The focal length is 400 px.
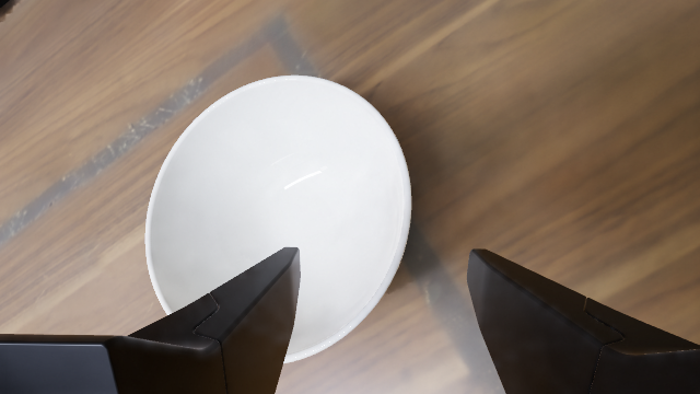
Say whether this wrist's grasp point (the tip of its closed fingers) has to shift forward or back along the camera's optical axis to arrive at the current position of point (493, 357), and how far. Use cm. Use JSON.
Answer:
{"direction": "back", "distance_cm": 1.9}

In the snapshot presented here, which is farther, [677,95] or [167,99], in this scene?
[167,99]

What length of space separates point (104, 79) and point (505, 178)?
339mm

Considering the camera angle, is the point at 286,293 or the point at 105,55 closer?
the point at 286,293

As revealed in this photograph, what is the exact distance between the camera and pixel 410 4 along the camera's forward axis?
0.269 m

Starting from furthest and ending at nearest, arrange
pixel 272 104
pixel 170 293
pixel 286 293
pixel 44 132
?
1. pixel 44 132
2. pixel 272 104
3. pixel 170 293
4. pixel 286 293

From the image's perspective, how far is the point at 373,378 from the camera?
0.708 ft

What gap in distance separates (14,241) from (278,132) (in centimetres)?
26.4

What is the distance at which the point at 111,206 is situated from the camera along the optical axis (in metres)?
0.306

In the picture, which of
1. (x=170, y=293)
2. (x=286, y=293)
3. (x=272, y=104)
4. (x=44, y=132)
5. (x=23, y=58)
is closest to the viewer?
(x=286, y=293)

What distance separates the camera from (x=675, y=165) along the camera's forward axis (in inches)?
7.77

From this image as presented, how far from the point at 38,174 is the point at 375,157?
0.310 meters

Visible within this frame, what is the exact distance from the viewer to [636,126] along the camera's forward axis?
207 mm

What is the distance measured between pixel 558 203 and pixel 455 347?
0.306ft

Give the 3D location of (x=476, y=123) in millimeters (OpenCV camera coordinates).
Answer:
(75, -44, 234)

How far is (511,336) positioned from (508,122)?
17.1 cm

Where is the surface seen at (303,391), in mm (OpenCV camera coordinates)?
(-26, 111, 225)

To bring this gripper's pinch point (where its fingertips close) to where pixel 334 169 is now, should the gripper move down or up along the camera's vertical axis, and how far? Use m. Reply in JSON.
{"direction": "up", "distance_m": 0.036}

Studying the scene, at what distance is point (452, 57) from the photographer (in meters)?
0.249

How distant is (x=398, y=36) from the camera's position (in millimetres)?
265

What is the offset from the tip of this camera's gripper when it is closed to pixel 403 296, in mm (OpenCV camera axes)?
(20, 36, 110)

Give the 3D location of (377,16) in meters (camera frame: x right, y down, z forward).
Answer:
(0.019, -0.125, 0.274)

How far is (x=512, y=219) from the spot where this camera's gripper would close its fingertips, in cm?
13.0

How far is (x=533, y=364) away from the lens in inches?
3.01

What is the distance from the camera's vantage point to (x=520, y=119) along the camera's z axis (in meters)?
0.227

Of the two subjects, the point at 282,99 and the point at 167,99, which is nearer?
the point at 282,99

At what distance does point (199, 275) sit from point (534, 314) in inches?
7.33
